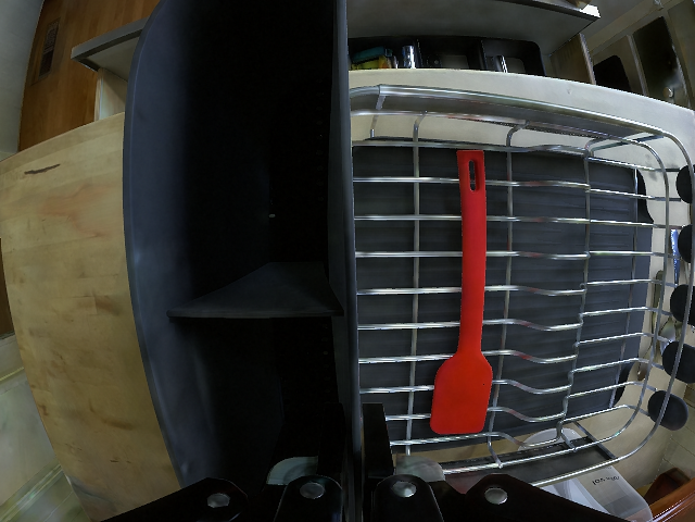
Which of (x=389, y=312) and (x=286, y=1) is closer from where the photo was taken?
(x=286, y=1)

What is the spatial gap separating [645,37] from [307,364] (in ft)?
3.987

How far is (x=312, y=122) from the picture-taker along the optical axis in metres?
0.166

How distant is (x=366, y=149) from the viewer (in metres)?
0.293

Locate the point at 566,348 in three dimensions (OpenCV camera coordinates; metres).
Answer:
(0.238, 0.095, 0.318)

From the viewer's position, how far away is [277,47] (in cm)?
11.6

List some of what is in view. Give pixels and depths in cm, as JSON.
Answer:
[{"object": "dish drying rack", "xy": [422, 102], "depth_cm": 23.2}, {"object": "red spatula", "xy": [468, 392], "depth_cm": 28.6}]

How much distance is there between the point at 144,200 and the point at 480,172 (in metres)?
0.253

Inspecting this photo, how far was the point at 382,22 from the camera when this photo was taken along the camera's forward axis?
1.372ft

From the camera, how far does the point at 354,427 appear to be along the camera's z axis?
3.08 inches

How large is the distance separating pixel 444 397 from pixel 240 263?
0.780ft

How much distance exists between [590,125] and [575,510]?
0.977 ft

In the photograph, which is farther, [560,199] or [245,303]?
[560,199]

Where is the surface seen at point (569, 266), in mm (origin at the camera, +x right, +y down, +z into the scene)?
(230, 6, 309)

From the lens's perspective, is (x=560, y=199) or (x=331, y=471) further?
(x=560, y=199)

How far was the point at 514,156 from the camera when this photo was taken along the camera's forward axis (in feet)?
0.979

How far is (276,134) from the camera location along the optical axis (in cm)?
16.7

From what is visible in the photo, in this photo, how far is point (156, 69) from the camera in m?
0.072
